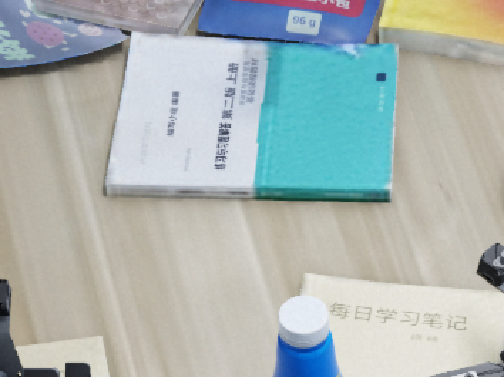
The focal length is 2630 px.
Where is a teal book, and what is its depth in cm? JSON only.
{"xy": [276, 147], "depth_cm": 251.4}
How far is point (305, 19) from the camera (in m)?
2.61
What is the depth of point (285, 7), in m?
2.62
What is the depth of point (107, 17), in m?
2.62
